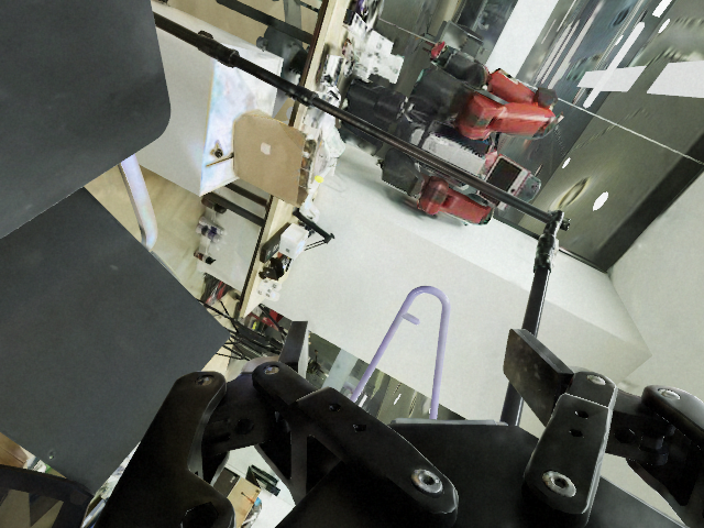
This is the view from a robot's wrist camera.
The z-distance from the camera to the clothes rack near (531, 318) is 523 mm.
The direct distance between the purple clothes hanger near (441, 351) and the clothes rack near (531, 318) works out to 262 mm.
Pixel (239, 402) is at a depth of 104 mm.
